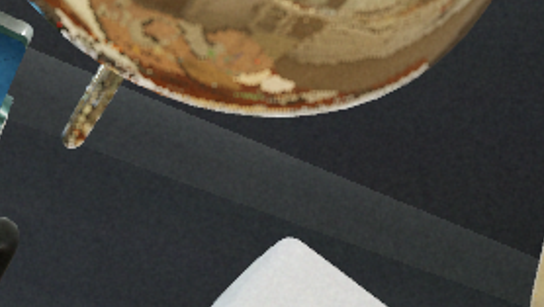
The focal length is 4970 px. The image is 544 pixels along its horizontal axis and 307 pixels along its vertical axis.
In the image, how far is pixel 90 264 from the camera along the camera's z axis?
3.113 metres

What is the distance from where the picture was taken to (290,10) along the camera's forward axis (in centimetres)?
96.5

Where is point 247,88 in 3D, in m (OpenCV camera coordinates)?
(-0.005, -0.013, 0.982)

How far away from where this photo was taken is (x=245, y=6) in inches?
37.95

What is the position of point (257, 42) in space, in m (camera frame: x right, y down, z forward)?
(-0.003, -0.022, 0.970)

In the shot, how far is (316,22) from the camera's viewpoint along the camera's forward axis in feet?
3.176

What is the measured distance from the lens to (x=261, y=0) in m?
0.963

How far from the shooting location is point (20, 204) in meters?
3.122

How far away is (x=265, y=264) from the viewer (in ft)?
6.110

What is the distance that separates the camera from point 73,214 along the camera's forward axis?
3132mm

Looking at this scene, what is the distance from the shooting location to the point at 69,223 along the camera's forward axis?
312.7 cm
